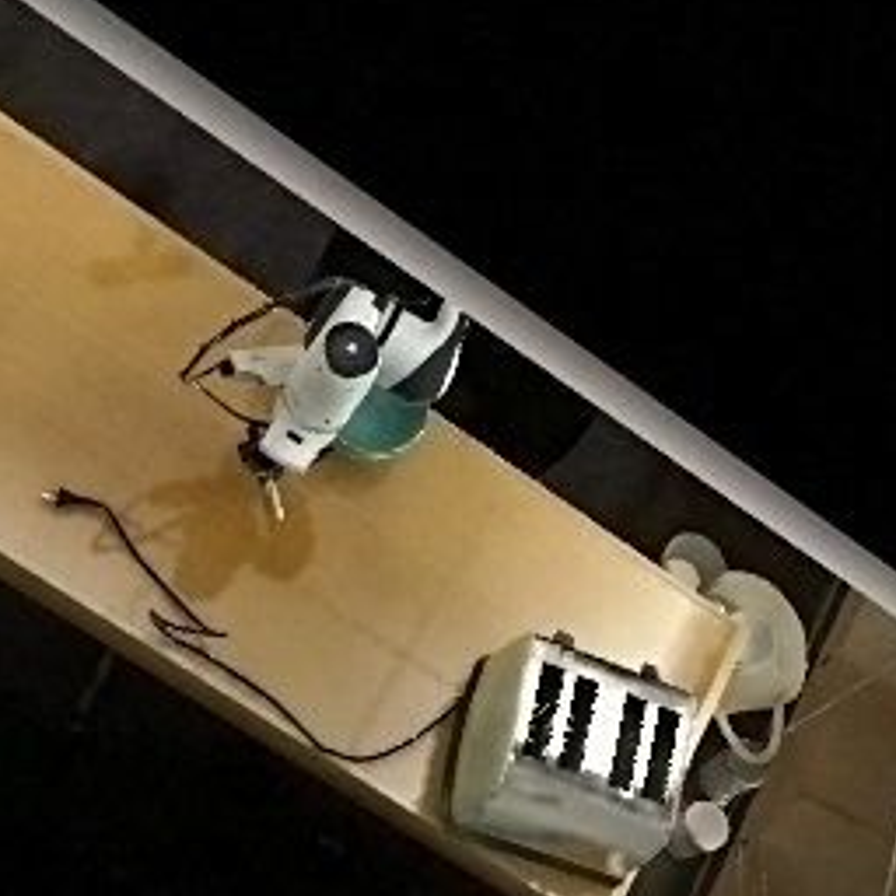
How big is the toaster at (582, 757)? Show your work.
Real size ≈ 32.8 cm
Endpoints: (455, 715), (680, 790)
Size in the image = √((680 - 455)² + (790 - 715)²) = 237 px
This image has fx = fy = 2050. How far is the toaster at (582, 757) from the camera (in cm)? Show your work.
Distance = focal length · real size / size in the image = 2050 · 32.8 / 237 = 283.7 cm
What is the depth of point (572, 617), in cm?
294.0
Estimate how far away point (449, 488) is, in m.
2.91
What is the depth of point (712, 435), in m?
0.95
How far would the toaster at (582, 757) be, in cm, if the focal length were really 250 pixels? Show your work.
Distance = focal length · real size / size in the image = 250 · 32.8 / 237 = 34.6 cm
